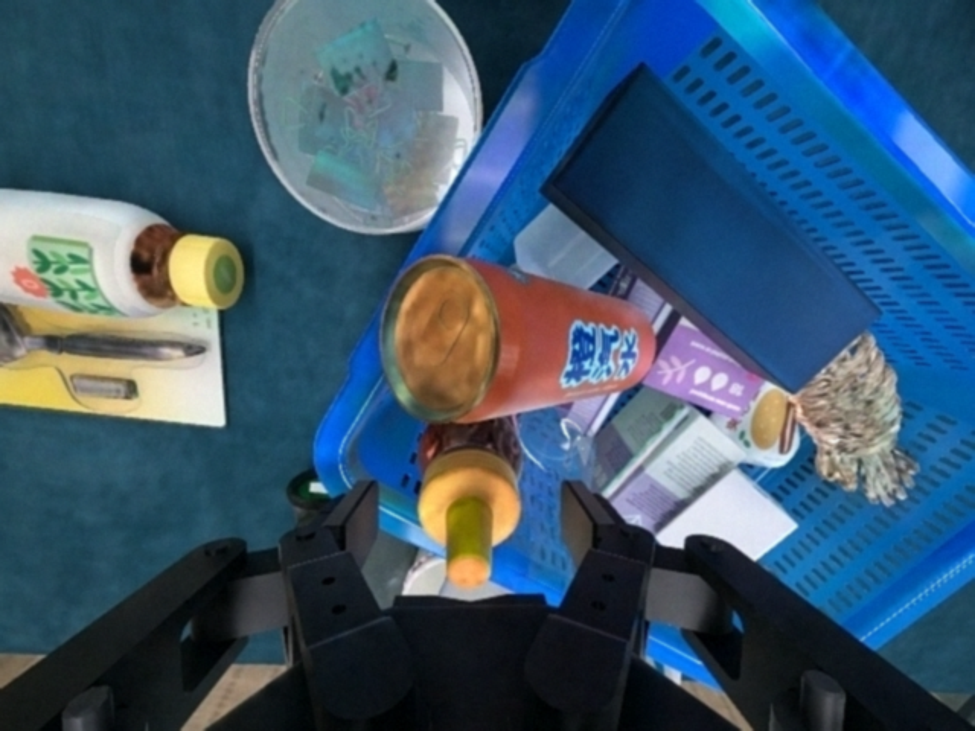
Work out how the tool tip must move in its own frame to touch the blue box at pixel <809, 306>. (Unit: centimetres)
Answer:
15.6 centimetres right, 7.7 centimetres up and 3.2 centimetres forward.
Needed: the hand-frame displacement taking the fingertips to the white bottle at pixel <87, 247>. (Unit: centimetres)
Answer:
18.4 centimetres left, 10.6 centimetres up and 5.7 centimetres forward.
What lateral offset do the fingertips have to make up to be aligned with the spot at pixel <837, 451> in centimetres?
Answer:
23.4 centimetres right.
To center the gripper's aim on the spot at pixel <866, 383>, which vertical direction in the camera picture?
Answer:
Up.
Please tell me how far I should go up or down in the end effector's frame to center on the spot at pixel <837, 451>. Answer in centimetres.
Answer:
1.1 centimetres down.
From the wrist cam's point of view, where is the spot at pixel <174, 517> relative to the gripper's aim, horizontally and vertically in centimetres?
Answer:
23.7 centimetres left and 8.2 centimetres down.
